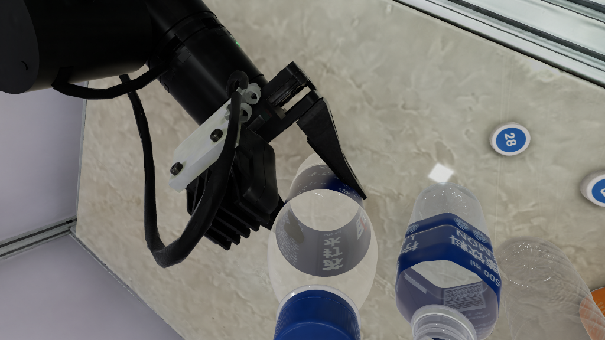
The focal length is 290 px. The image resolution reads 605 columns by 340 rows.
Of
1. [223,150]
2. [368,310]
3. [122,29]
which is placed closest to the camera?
[223,150]

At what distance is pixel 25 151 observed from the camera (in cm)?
59.9

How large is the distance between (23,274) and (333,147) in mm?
816

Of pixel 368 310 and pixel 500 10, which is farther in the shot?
pixel 368 310

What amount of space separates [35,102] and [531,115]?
0.787 metres

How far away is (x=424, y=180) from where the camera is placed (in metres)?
0.325

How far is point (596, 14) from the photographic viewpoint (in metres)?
0.243

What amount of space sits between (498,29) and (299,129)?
0.226m

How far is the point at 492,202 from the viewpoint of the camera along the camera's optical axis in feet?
0.988

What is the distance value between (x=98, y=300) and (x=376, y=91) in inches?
29.02

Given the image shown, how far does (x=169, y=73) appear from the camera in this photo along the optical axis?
0.176 metres

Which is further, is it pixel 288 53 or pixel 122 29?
pixel 288 53

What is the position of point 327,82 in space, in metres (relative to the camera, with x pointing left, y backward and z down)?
(-0.030, -0.346, -0.103)

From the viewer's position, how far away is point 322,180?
192 millimetres

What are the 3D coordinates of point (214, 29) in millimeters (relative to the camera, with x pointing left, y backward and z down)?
(54, -180, -86)

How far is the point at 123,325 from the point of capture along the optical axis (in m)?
0.634

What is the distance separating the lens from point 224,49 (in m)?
0.179
